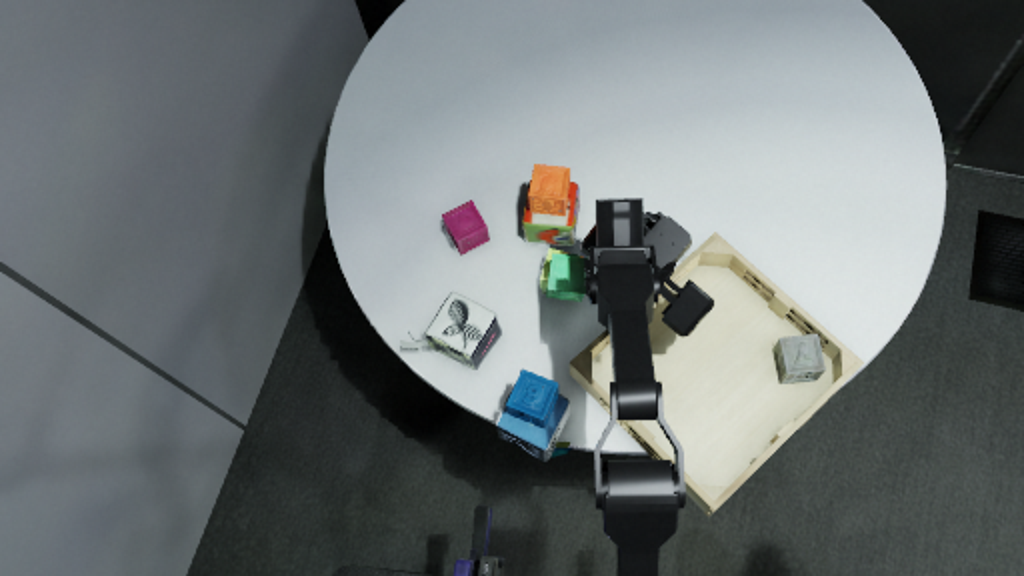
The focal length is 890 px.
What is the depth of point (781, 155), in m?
1.430
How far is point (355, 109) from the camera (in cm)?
152.3
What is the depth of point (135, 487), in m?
1.670
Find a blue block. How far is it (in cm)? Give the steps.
Pixel: (527, 401)
Opposite edges: (512, 390), (553, 407)
Apparent span = sqrt((553 - 512)^2 + (407 - 390)^2) = 44 px
True span: about 6.2 cm
Depth = focal length * true span / apparent span = 890 * 6.2 / 44 = 125.4 cm
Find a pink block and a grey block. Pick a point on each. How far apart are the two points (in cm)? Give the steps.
Pink block: pixel (473, 225), depth: about 136.5 cm
Grey block: pixel (789, 353), depth: about 124.7 cm
Gap in the image plane: about 48.8 cm
Depth gap = 136.5 - 124.7 = 11.8 cm
Distance = sqrt(gap in the image plane^2 + depth gap^2) = sqrt(48.8^2 + 11.8^2) = 50.2 cm
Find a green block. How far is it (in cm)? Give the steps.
Pixel: (567, 275)
Opposite edges: (564, 299), (570, 256)
Apparent span = sqrt((570 - 564)^2 + (299 - 256)^2) = 43 px
True span: about 6.6 cm
Depth = focal length * true span / apparent span = 890 * 6.6 / 43 = 136.6 cm
